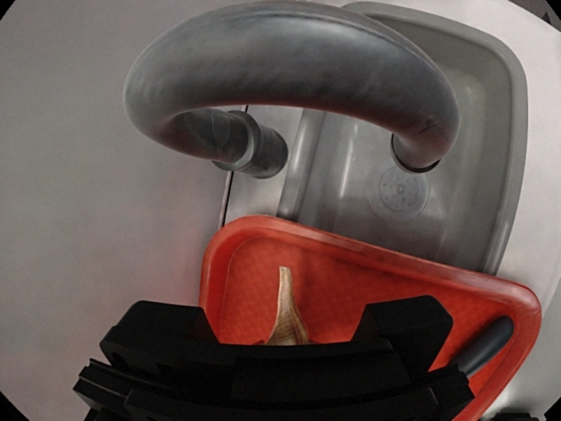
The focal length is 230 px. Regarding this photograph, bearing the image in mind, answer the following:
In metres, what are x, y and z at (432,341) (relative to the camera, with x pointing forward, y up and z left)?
(0.040, -0.030, -0.035)

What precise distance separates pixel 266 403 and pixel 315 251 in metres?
0.138

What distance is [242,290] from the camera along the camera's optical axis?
0.188 meters

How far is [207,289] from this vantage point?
0.185 m

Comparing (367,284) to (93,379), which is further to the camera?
(367,284)

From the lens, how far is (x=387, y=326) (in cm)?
3.9

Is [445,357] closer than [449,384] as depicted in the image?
No

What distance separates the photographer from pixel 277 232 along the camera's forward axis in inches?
6.30

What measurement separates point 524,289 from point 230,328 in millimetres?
250

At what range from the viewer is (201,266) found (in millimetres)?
184

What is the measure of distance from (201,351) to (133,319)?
0.066 ft

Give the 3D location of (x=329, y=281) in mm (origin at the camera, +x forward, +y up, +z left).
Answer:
(161, -52, -35)

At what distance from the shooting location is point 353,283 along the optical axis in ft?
0.508

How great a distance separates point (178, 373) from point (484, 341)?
0.617 feet

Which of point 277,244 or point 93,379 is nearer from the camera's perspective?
point 93,379

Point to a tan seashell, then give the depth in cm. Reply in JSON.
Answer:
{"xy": [285, 332], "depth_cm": 13.0}

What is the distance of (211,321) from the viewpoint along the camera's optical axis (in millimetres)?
194
